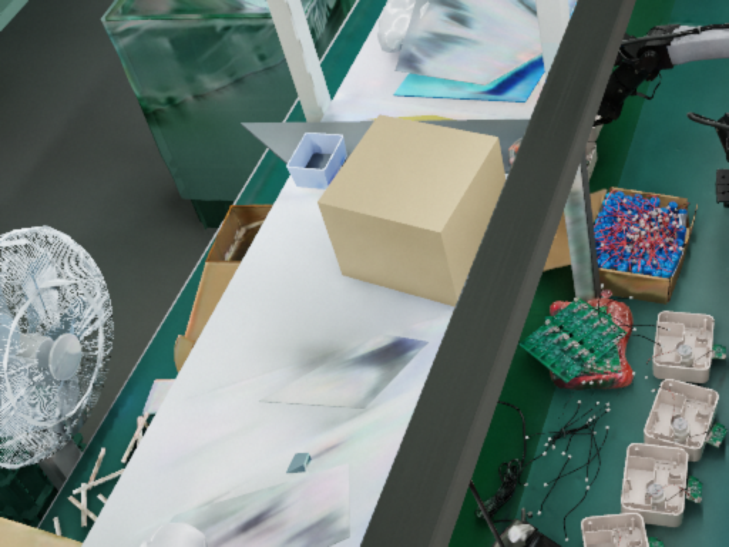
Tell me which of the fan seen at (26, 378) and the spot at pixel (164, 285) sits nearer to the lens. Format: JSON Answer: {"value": "fan seen at (26, 378)"}
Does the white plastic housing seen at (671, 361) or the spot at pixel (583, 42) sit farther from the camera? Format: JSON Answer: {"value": "white plastic housing seen at (671, 361)"}
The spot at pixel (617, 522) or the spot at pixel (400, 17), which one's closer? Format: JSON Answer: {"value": "spot at pixel (617, 522)"}
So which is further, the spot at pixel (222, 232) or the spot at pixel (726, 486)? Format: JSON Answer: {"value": "spot at pixel (222, 232)"}
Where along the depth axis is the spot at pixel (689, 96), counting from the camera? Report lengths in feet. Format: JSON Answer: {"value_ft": 8.1}
